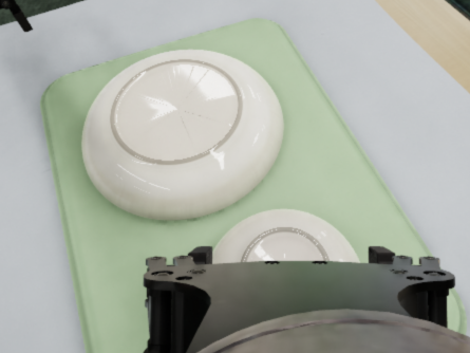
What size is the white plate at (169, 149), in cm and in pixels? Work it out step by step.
Real size ≈ 17.0 cm
Edges: (83, 159), (280, 109)
Apparent size = √((280 - 83)² + (159 - 109)²) = 203 px
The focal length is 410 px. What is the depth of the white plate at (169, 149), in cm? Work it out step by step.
Depth = focal length × real size / apparent size = 410 × 17.0 / 203 = 34.3 cm
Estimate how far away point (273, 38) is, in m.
0.44
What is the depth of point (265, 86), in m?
0.38
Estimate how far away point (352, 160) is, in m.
0.36
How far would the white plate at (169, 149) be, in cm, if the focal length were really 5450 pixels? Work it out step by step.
Depth = focal length × real size / apparent size = 5450 × 17.0 / 203 = 456.4 cm
